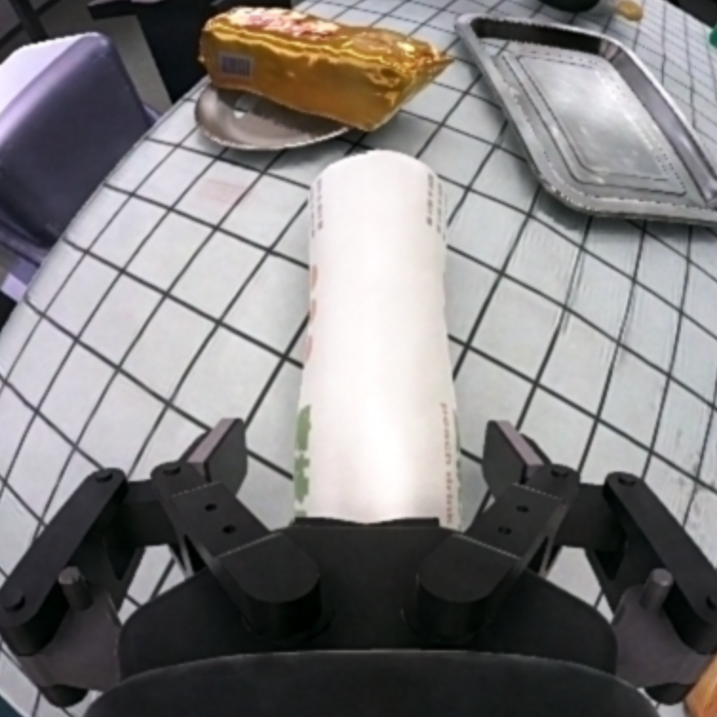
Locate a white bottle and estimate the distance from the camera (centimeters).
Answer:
(379, 206), 15.3 centimeters

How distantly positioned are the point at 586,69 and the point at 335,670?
43.3cm

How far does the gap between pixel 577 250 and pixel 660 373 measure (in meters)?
0.083

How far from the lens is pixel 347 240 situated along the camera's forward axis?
0.153 metres

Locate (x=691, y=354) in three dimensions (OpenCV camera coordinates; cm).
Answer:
(19.0, -0.7, 19.4)

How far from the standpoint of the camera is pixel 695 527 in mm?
161

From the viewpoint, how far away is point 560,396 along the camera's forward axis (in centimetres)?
18.7

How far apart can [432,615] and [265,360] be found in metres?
0.157

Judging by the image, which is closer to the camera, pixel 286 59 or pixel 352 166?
pixel 352 166

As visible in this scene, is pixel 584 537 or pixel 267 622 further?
pixel 584 537

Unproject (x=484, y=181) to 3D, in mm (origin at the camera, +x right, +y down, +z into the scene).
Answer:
(72, -106, 231)

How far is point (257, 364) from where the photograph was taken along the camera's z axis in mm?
195

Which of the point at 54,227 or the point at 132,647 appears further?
the point at 54,227

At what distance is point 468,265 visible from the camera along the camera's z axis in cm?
21.1

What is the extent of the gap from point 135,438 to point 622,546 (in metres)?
0.201

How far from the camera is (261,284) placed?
0.209 metres

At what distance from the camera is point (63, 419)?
18.7 centimetres

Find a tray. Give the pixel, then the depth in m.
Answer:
[594, 96], 0.268 m

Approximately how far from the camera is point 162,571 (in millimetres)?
163

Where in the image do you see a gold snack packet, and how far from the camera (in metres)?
[278, 42], 0.203 metres
